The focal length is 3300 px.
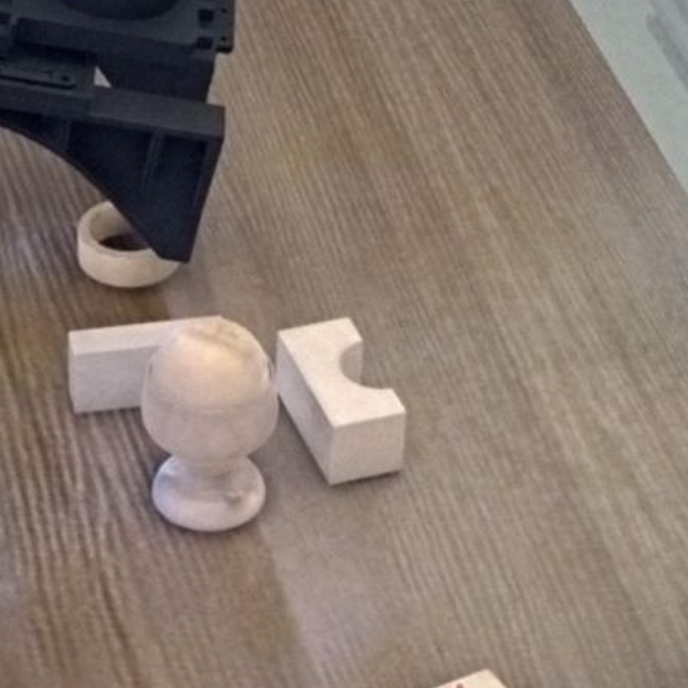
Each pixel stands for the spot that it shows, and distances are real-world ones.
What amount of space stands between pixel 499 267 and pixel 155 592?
0.244 meters

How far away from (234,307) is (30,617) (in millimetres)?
200

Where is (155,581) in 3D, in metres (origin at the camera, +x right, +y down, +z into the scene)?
(-0.068, 0.086, 1.195)

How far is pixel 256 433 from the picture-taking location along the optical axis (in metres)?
1.192

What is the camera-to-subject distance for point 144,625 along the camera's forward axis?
117.7 cm

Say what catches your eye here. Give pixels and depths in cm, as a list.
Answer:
- light wooden arch block [306,358]: 125.3 cm
- wooden egg cup [194,470]: 121.0 cm

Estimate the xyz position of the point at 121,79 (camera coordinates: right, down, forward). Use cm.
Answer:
(-9.0, -10.7, 133.9)

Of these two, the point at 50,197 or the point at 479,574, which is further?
the point at 50,197

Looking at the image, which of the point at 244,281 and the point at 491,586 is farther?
the point at 244,281

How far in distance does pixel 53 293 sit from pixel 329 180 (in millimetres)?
140

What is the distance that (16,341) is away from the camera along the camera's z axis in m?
1.305

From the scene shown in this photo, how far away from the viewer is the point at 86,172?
49.86 inches

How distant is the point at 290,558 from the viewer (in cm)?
120.8

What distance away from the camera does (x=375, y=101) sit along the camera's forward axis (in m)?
1.451

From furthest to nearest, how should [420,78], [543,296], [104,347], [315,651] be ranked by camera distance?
[420,78]
[543,296]
[104,347]
[315,651]

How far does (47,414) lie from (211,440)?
0.354ft

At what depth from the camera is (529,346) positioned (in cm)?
131.5

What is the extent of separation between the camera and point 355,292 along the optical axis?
1339 millimetres
